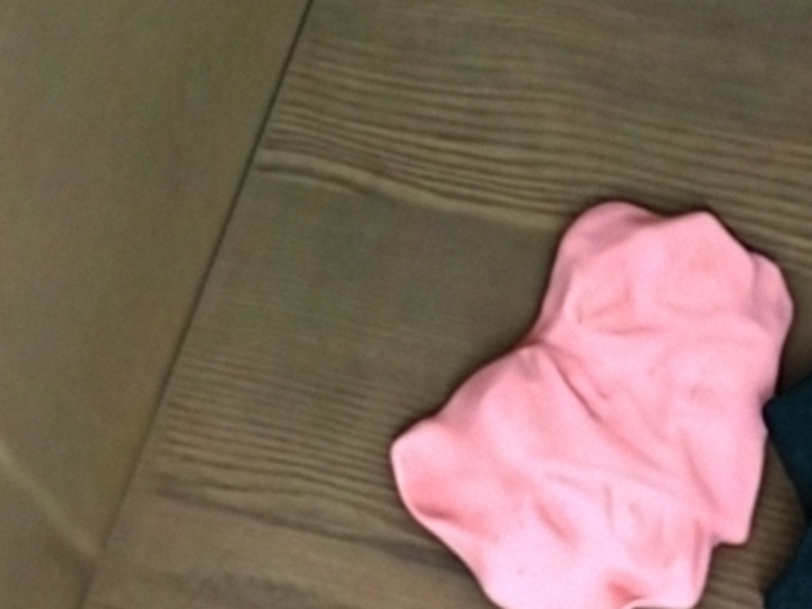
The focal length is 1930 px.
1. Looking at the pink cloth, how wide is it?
about 14.1 cm
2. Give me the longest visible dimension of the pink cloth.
about 21.9 cm
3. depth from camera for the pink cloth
about 94.3 cm
